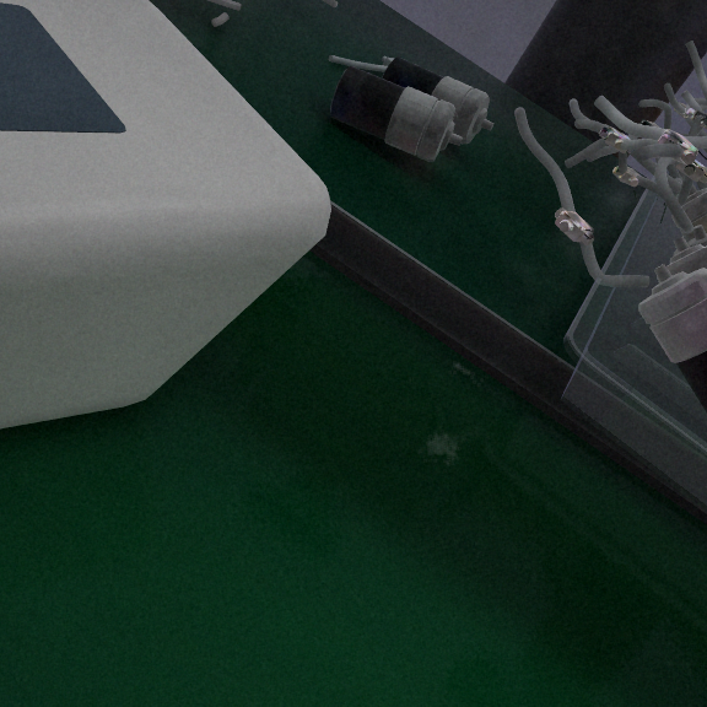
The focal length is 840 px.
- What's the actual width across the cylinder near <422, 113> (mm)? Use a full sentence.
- Edge to edge, the cylinder near <422, 113> spans 26 mm.
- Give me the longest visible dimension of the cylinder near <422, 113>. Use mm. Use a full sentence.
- Tip to tip, the cylinder near <422, 113> measures about 60 mm.
